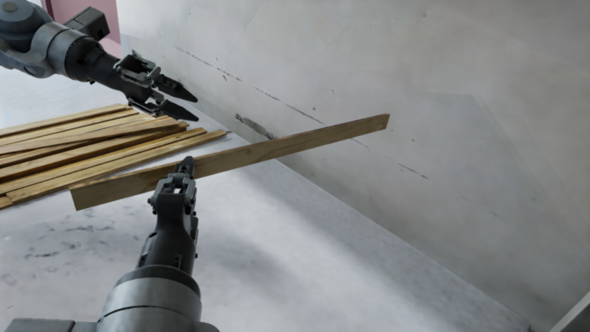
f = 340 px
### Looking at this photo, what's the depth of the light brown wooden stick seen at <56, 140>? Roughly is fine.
0.78 m.

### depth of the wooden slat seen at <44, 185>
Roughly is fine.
0.68 m.

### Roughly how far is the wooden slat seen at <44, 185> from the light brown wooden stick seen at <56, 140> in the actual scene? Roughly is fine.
0.14 m.

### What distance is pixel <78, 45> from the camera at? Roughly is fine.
0.51 m.

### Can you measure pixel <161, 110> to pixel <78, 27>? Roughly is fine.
0.18 m.

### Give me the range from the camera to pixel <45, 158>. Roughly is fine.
0.73 m.

